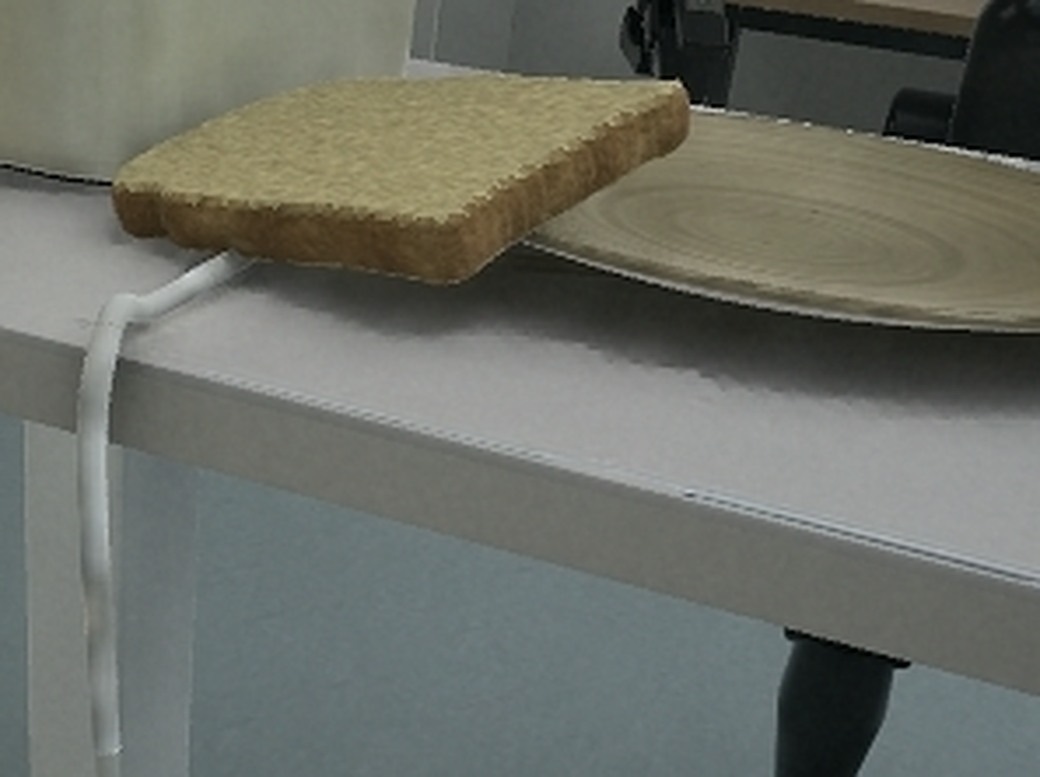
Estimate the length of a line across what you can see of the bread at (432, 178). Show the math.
Real size ≈ 15.8 cm
Opposite edges: (116, 178), (626, 178)
Size in the image = 626 − 116 = 510 px
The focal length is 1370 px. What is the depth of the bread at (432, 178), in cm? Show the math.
Depth = focal length × real size / size in the image = 1370 × 15.8 / 510 = 42.4 cm
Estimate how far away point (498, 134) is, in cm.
39.7
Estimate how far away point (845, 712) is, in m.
1.09
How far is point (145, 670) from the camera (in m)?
0.74
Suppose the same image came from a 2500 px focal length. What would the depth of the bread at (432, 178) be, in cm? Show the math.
Depth = focal length × real size / size in the image = 2500 × 15.8 / 510 = 77.5 cm
